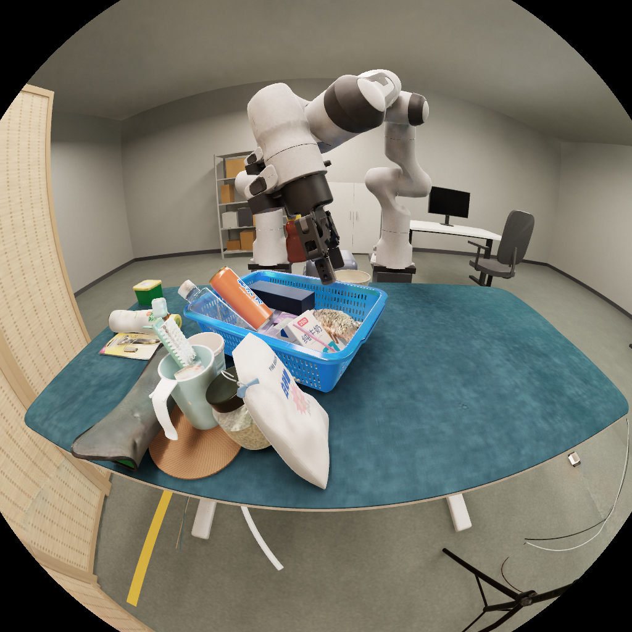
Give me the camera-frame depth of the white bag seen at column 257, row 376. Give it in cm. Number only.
23.5
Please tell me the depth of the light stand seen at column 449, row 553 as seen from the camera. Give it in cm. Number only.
54.7
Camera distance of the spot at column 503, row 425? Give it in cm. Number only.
30.9
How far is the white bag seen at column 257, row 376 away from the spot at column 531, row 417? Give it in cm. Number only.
45.0
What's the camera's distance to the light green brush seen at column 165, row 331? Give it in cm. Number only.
28.1
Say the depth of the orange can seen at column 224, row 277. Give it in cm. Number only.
48.7
